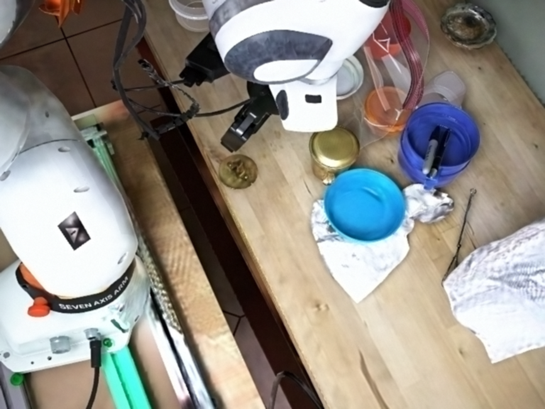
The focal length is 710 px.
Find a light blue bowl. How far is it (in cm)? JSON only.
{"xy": [355, 194], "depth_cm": 104.8}
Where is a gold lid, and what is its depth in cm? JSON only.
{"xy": [240, 177], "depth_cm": 105.4}
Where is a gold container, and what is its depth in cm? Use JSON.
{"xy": [331, 159], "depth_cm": 100.1}
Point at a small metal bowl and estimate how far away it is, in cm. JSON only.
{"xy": [474, 24], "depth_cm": 119.1}
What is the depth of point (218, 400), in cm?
96.3
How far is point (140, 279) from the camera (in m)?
0.947
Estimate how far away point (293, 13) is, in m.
0.680
